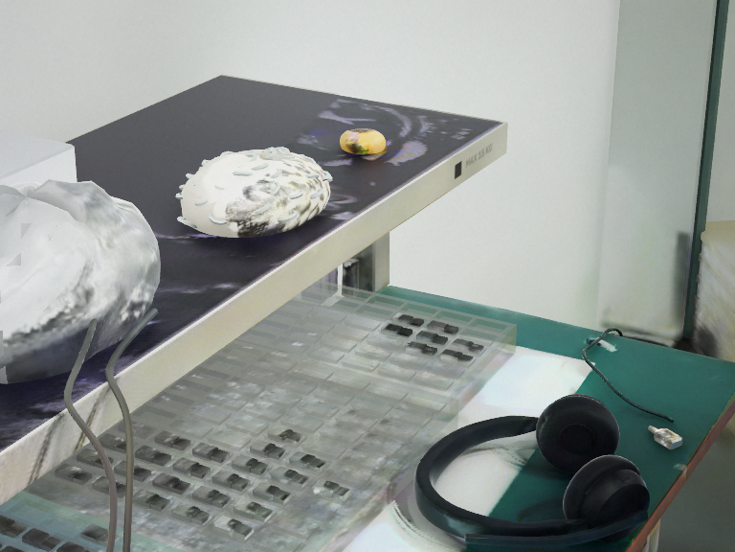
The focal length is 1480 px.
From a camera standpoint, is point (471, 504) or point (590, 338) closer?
point (471, 504)

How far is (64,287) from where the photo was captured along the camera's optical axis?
0.970 meters

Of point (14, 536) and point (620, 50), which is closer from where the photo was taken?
point (14, 536)

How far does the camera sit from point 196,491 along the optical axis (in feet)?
3.808

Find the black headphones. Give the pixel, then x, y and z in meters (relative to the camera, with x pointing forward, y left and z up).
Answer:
(590,505), at (1.142, -0.172, -0.177)

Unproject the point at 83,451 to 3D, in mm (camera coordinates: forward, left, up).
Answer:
(1214, 233, -144)

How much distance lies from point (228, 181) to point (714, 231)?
185.3 cm

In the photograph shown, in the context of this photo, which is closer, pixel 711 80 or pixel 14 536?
pixel 14 536

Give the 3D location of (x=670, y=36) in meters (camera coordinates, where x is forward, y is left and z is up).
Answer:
(2.738, -0.560, 0.442)

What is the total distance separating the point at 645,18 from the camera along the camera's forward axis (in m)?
2.749

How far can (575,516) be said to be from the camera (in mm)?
1154

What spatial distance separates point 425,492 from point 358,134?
36.8 cm

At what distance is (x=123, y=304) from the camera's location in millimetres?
1013

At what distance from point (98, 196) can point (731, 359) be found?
6.476ft

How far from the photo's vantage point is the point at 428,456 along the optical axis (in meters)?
1.236

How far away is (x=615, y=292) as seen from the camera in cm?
298.9

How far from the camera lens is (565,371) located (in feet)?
4.686

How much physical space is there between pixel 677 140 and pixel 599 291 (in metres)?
0.370
